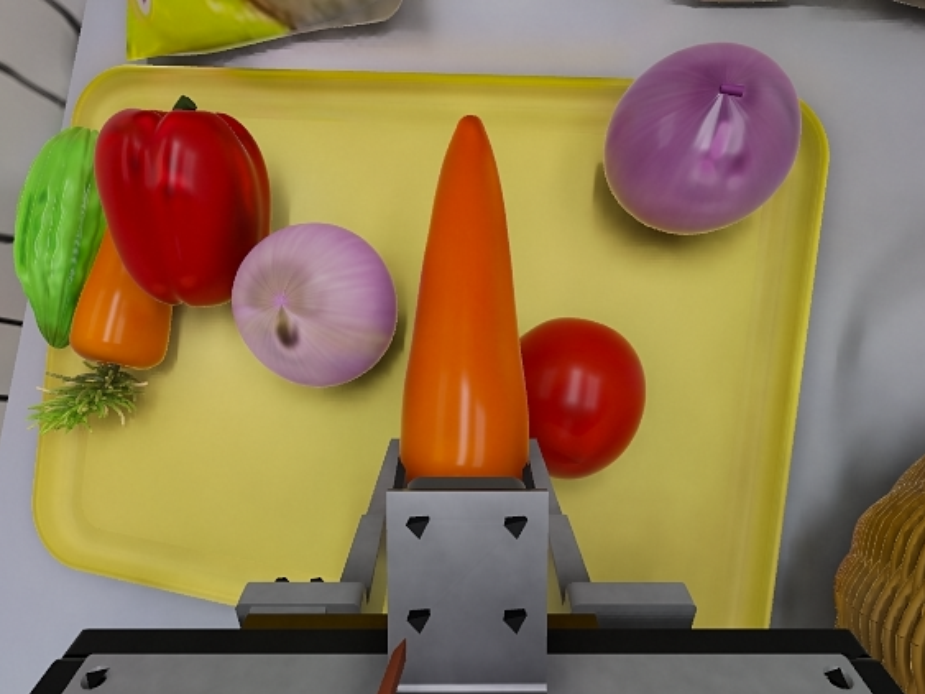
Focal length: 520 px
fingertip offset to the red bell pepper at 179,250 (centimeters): 13 to the left, then 5 up, then 9 forward
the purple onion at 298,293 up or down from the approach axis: up
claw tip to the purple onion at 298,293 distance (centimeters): 11
